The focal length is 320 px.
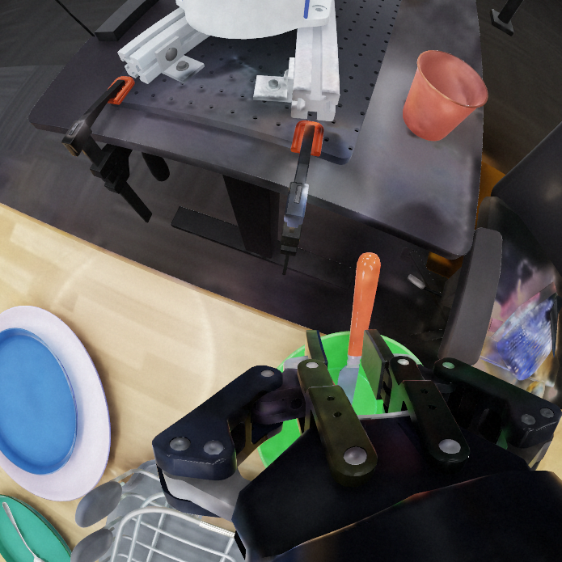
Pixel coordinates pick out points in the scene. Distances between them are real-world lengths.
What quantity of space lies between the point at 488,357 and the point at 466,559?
0.62m

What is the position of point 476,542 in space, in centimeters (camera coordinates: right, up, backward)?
(2.4, -3.2, -2.4)

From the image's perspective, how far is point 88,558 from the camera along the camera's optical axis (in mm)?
161

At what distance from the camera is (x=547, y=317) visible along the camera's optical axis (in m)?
0.48

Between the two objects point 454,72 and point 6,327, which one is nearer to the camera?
point 454,72

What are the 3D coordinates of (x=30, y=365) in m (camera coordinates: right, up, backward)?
(-0.308, -0.105, -0.298)

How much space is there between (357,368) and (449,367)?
0.15 meters

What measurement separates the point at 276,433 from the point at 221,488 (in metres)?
0.05

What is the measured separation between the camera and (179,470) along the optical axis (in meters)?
0.07

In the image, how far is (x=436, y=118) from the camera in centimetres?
26.6

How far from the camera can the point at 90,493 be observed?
0.17 m

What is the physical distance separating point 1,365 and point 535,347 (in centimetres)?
88.7

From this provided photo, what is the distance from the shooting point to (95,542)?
0.17m

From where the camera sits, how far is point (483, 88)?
0.24 m

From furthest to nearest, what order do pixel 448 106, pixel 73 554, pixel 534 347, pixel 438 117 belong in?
pixel 534 347
pixel 438 117
pixel 448 106
pixel 73 554

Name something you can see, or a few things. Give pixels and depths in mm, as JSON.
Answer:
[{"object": "blue plate", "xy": [9, 391], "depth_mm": 291}, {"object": "red container", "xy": [453, 97], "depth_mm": 283}, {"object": "knife", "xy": [361, 289], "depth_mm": 227}, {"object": "dark green plate", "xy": [29, 526], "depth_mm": 255}, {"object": "silver spoon", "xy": [6, 509], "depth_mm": 254}]

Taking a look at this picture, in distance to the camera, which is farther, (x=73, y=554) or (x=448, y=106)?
(x=448, y=106)

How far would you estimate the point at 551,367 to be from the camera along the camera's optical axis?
1.650 ft
